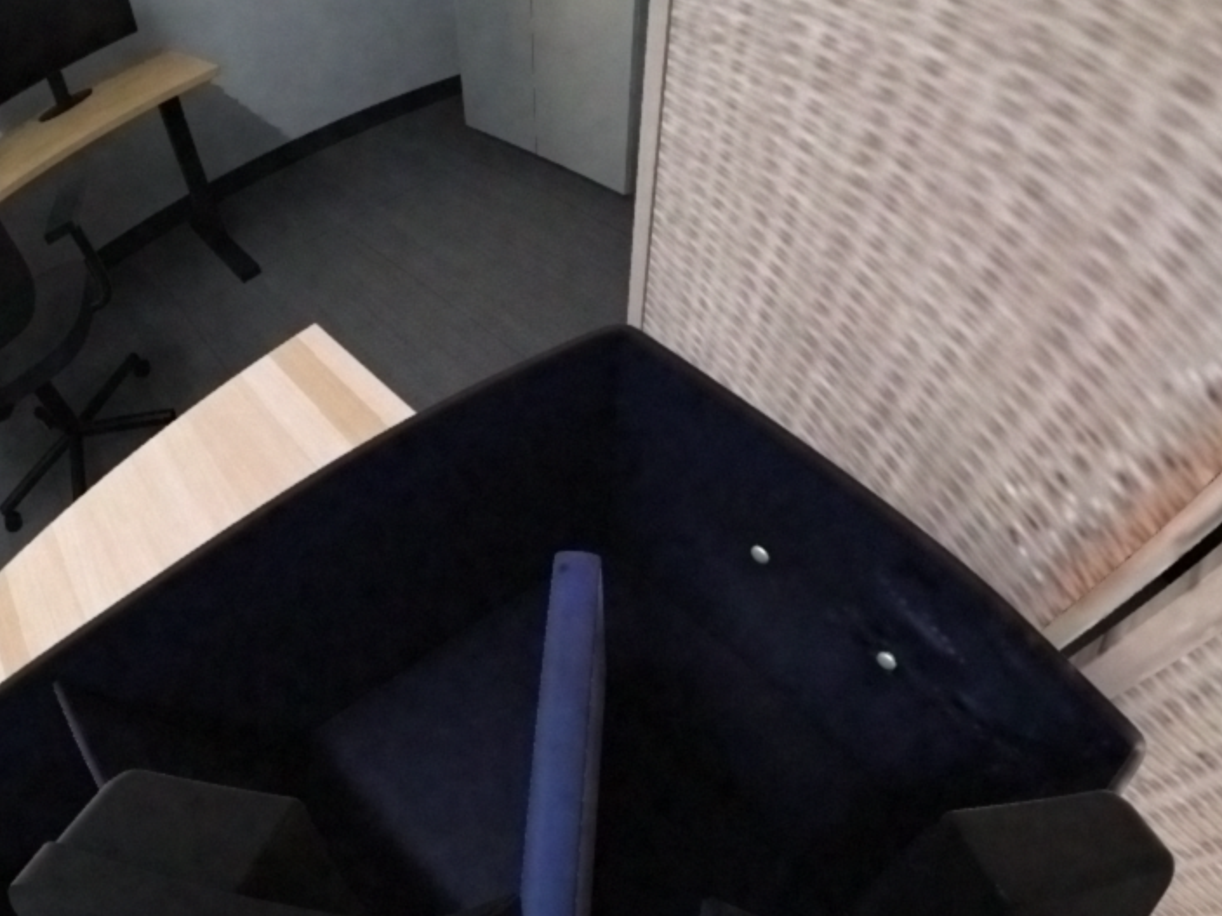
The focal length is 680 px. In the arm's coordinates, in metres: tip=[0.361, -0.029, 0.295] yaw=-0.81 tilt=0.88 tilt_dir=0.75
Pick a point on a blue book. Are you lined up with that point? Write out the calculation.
Blue book: at (581, 593)
Spot straight below the gripper: (600, 910)
Error right in the picture ≈ -0.013 m
Error up in the picture ≈ 0.123 m
Picture right, in the arm's axes = (cos(yaw), sin(yaw)) = (cos(-0.81), sin(-0.81)) = (0.689, -0.724)
Picture up, in the arm's axes = (-sin(yaw), cos(yaw)) = (0.724, 0.689)
Move = error right · picture right + error up · picture up = -0.013 · (0.689, -0.724) + 0.123 · (0.724, 0.689) = (0.080, 0.094) m
New position = tip + move = (0.361, -0.029) + (0.080, 0.094) = (0.441, 0.065) m
Length of the move = √(0.080² + 0.094²) = 0.123 m
Lined up (within 0.02 m)? 0.123 ≥ 0.02, so no
